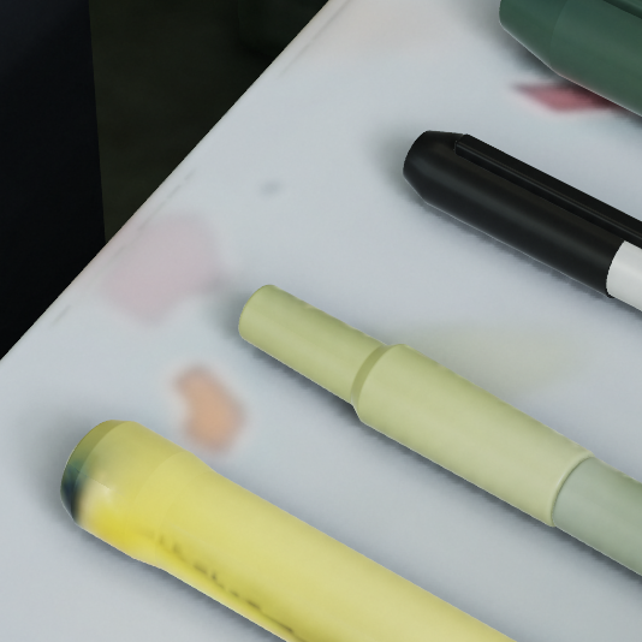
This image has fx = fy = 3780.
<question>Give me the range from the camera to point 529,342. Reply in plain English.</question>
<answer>Estimated at 18.4 inches.</answer>
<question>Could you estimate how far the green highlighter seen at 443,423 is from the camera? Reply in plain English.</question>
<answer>17.5 inches from the camera.</answer>
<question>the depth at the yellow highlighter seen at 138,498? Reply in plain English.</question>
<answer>About 17.0 inches.</answer>
